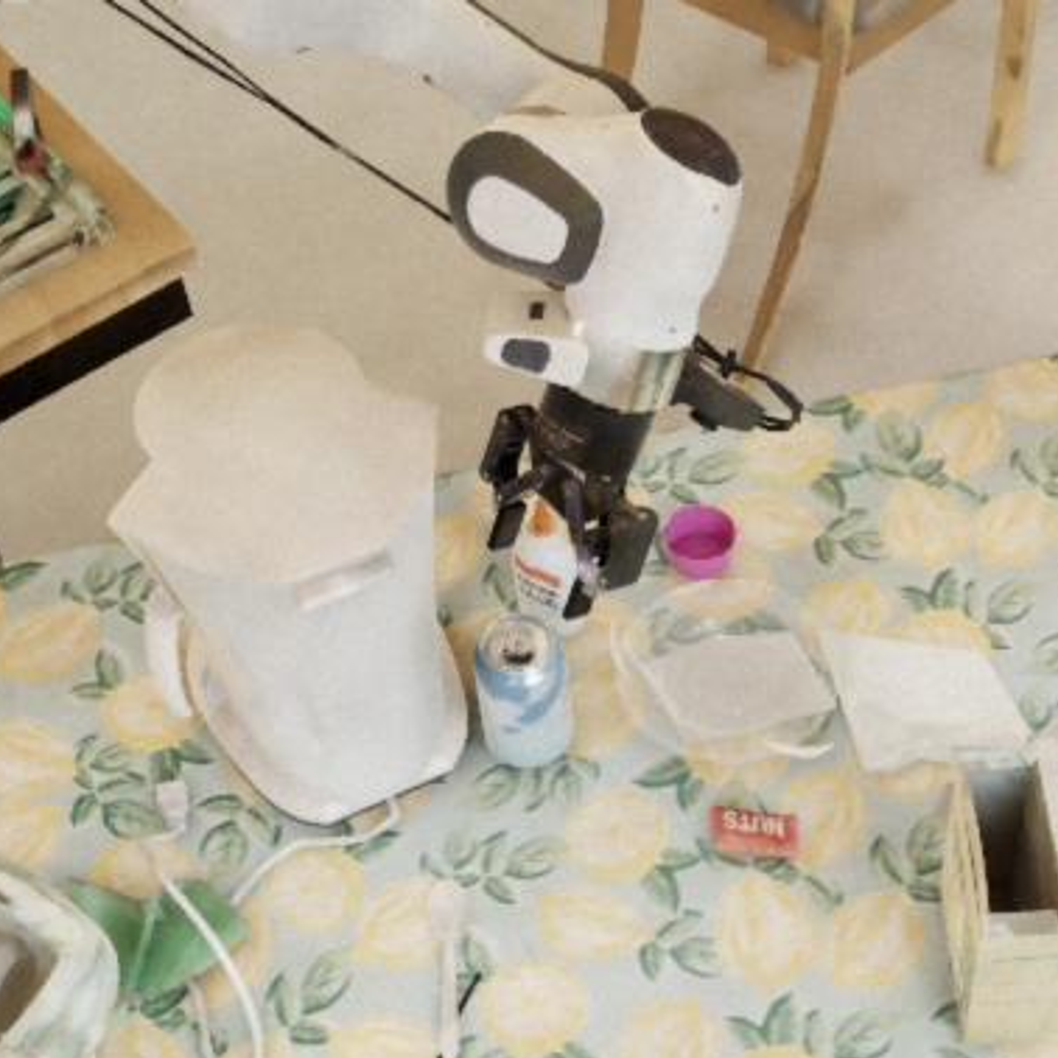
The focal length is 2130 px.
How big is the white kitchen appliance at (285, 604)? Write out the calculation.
Real size ≈ 36.8 cm
Endpoints: (263, 322), (303, 822)
Size in pixels = √((303 - 263)² + (822 - 322)²) = 502 px
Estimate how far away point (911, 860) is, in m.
1.53
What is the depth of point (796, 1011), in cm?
146.2
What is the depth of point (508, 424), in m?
1.46
